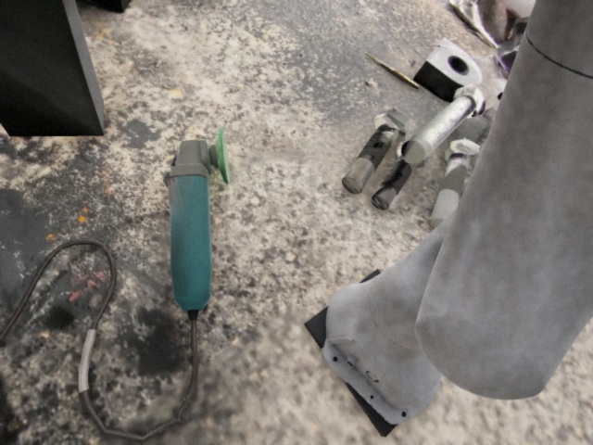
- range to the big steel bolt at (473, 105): 84.3cm.
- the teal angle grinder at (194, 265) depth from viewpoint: 54.4cm.
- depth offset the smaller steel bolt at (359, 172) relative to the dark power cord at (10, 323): 21.4cm.
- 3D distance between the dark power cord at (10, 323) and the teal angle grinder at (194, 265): 25.1cm.
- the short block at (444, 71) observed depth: 89.5cm.
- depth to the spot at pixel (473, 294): 25.7cm.
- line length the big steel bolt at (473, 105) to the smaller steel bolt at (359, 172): 35.6cm.
